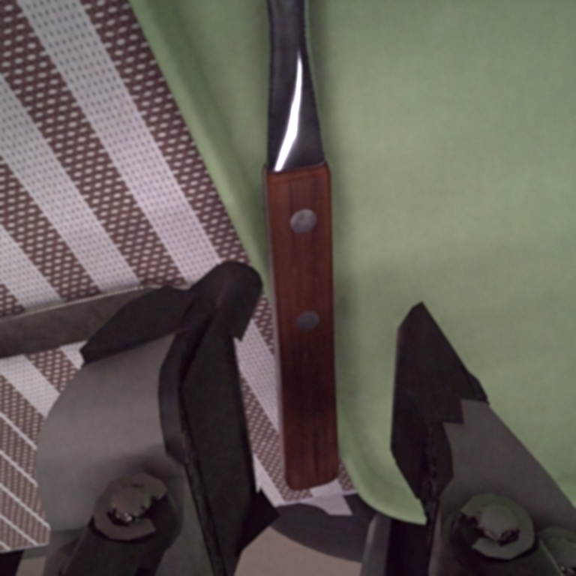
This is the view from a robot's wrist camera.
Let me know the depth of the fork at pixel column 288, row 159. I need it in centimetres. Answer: 12.1 cm
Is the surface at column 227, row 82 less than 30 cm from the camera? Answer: yes
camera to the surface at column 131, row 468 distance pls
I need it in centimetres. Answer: 8.4 cm
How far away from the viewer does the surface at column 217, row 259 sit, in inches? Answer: 6.2 in
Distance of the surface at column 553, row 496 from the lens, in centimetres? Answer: 9.0 cm
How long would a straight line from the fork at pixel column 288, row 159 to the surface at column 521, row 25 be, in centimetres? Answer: 5.0 cm
